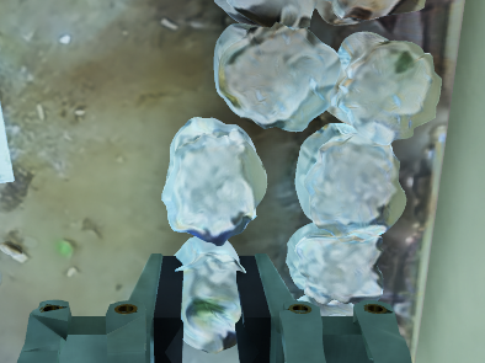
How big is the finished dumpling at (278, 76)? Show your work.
True span ≈ 3.9 cm
Endpoints: (214, 63), (332, 88)
Span in pixels = √((332 - 214)² + (88 - 63)²) = 121 px
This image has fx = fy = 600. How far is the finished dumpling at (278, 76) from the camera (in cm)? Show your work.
Distance from the camera = focal length × true span / span in pixels = 600 × 3.9 / 121 = 19.3 cm
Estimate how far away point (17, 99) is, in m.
0.210
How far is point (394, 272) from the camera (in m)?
0.228
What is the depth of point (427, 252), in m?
0.224
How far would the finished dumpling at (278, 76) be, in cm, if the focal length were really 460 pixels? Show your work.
Distance from the camera = focal length × true span / span in pixels = 460 × 3.9 / 121 = 14.8 cm
